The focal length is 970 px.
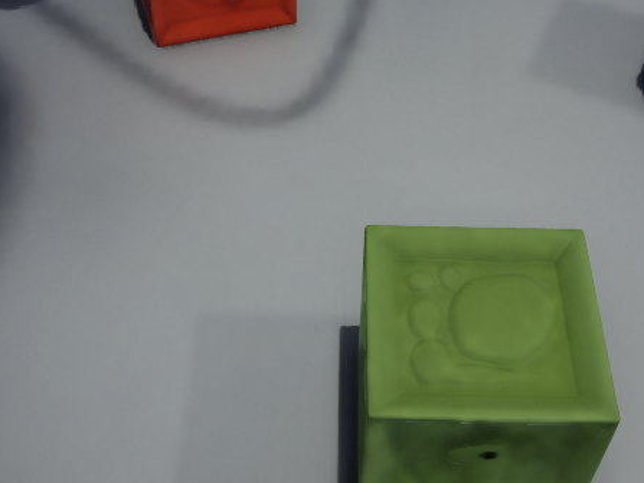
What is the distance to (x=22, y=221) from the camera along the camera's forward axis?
1.009 ft

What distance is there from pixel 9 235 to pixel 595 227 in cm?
18.4

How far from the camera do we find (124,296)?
0.289 meters

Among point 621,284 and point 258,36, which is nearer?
point 621,284

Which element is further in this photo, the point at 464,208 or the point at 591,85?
the point at 591,85

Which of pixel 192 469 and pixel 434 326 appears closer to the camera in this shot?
pixel 434 326

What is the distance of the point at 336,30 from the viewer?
0.372 m

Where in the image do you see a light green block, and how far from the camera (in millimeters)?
[455,417], 202 millimeters

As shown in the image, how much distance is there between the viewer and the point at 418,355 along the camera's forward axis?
0.215m

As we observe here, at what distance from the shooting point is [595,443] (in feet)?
0.688

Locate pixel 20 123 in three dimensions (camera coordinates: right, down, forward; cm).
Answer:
(-10.3, -4.0, 33.7)

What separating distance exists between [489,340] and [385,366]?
0.081 feet

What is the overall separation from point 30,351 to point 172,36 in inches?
5.47

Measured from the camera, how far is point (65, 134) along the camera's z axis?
0.333 m

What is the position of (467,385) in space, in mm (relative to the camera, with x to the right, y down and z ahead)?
(32, 31, 210)

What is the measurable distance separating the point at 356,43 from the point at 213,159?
7.9 centimetres

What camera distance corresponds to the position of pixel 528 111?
13.51 inches

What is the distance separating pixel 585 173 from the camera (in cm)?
32.3
